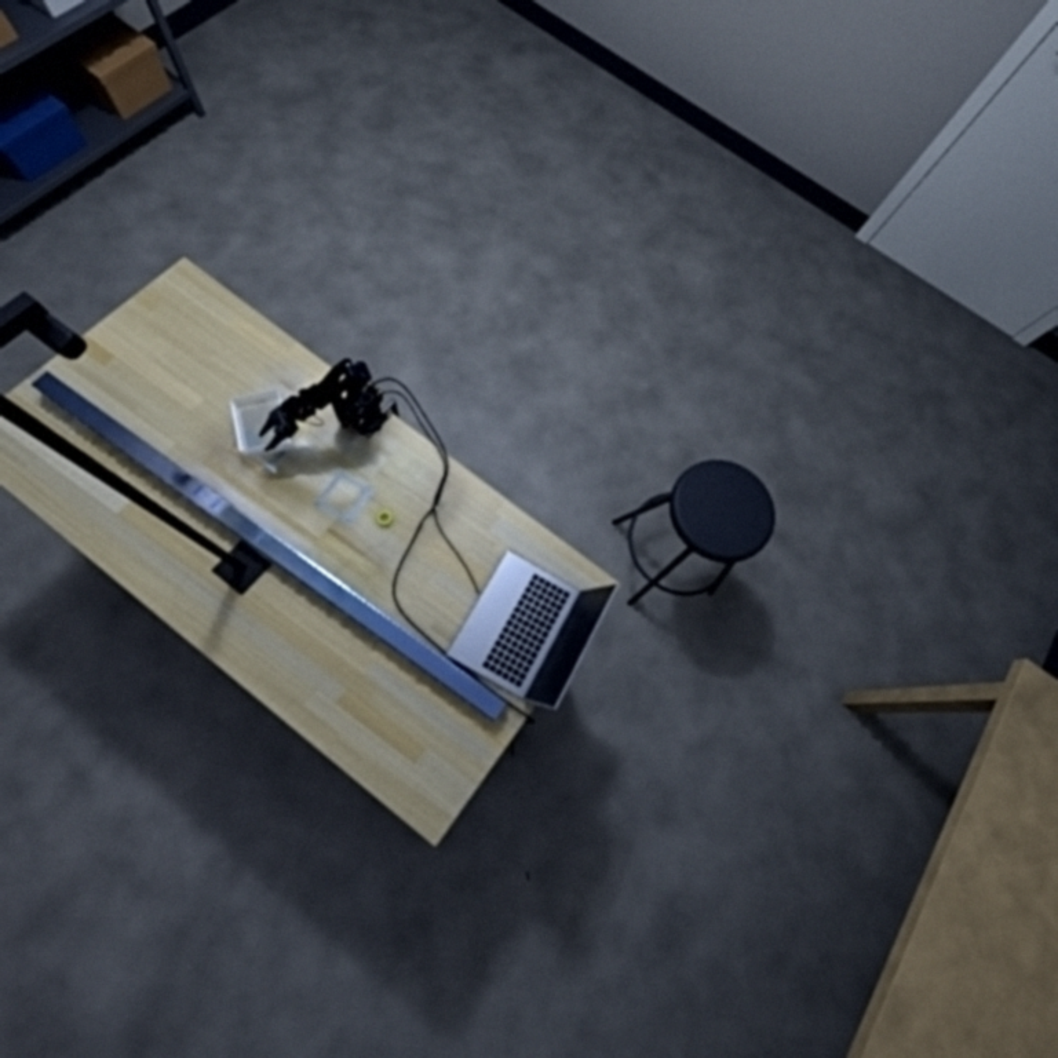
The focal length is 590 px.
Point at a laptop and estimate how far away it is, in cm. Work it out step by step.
Position in the image: (547, 615)
Edge pixels: (499, 685), (555, 575)
Apparent span = √((555 - 499)² + (685 - 575)²) = 123 px
Physical span ≈ 30.2 cm
Depth = focal length × physical span / apparent span = 590 × 30.2 / 123 = 144.9 cm
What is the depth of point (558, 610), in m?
1.457
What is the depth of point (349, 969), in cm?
185.9
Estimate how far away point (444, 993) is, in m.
1.868
